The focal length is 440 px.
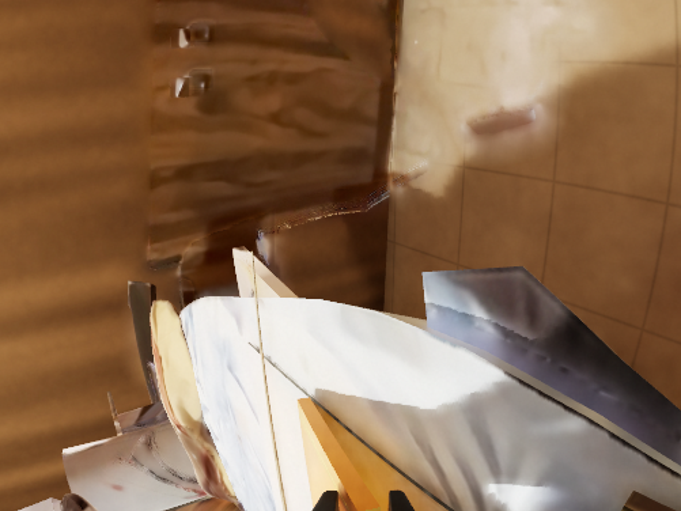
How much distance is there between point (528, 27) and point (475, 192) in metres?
0.407

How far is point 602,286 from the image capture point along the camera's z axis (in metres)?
0.769

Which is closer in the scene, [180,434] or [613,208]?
[180,434]

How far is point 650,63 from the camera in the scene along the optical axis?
1.947ft

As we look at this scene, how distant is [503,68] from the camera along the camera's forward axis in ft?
2.839

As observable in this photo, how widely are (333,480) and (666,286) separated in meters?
0.816

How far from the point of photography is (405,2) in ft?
3.472

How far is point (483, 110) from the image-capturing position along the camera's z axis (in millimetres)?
939

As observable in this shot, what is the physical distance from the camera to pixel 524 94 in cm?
83.9

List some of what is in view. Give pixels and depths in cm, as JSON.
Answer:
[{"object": "pale yellow scrap", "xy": [165, 349], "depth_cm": 37.0}]

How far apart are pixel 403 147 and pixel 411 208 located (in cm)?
17.2

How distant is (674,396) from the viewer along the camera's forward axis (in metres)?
0.652

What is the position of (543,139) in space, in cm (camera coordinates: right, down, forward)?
(41.9, -24.2, 82.6)

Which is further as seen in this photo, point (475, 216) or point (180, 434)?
point (475, 216)

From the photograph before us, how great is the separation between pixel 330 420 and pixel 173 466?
1.198 ft

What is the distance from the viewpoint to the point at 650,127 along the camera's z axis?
0.626 metres

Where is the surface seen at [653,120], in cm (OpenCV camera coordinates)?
(55.3, -24.1, 61.9)

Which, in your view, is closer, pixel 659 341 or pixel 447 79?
pixel 659 341
